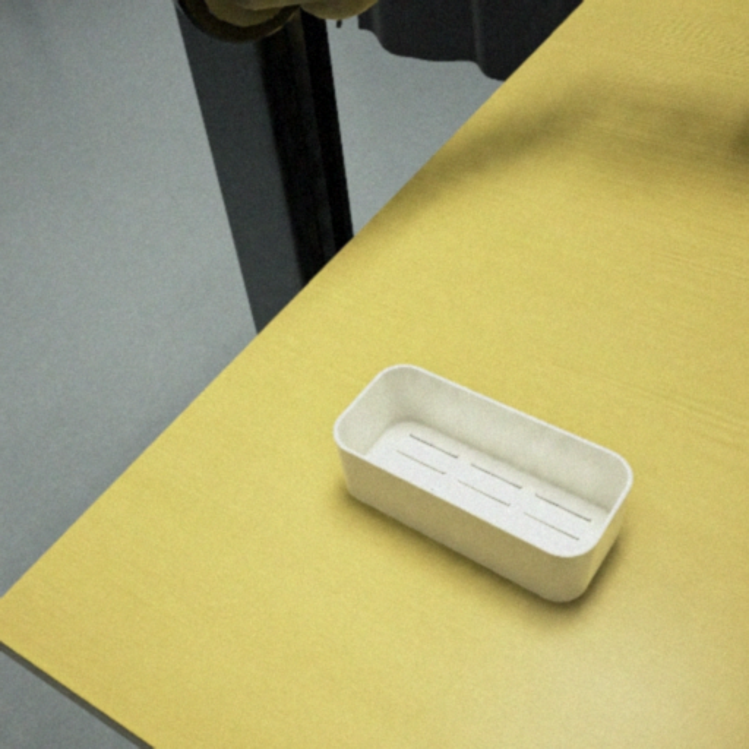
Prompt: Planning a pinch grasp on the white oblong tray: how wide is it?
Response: 0.08 m.

